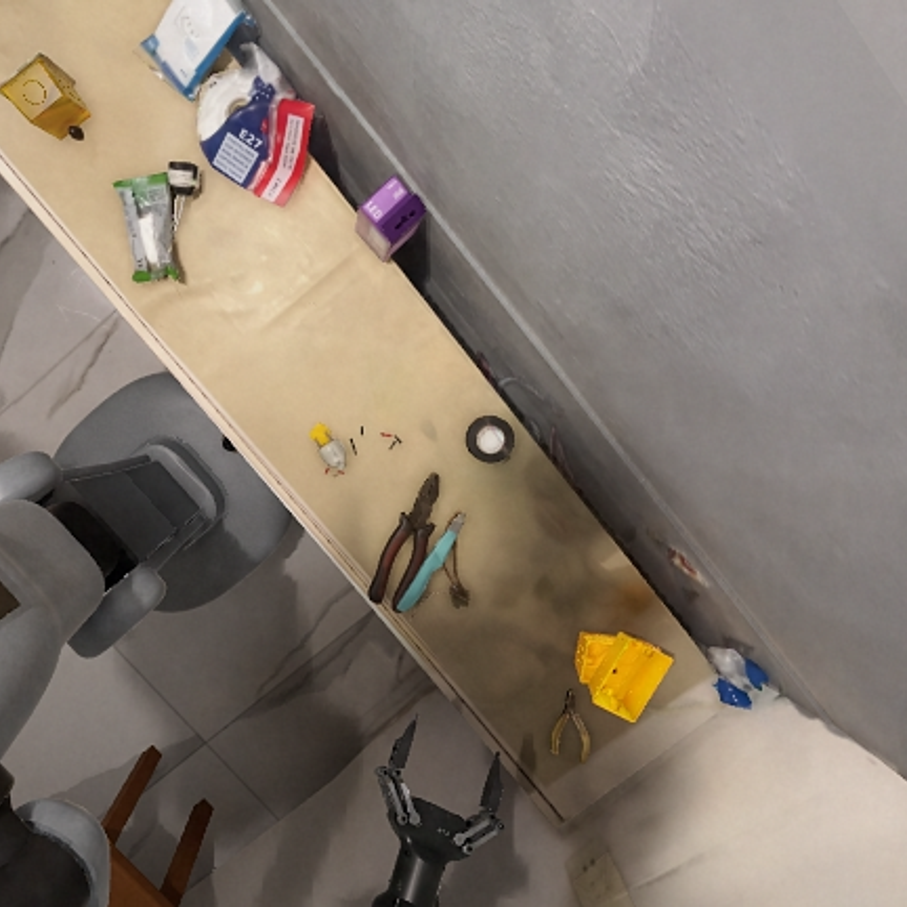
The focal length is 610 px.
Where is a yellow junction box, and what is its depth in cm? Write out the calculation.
Location: (630, 677)
Edge pixels: (608, 709), (647, 644)
Size in the image = sqrt((647 - 608)^2 + (709 - 644)^2) = 76 px
Physical size ≈ 10.6 cm
Depth = focal length * physical size / size in the image = 610 * 10.6 / 76 = 85.1 cm
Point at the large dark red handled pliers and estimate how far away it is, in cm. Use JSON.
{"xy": [410, 519], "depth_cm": 87.5}
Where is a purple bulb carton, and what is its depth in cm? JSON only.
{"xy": [395, 223], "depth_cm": 71.6}
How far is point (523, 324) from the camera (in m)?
0.73
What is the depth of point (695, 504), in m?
0.66
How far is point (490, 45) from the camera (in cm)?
39.0
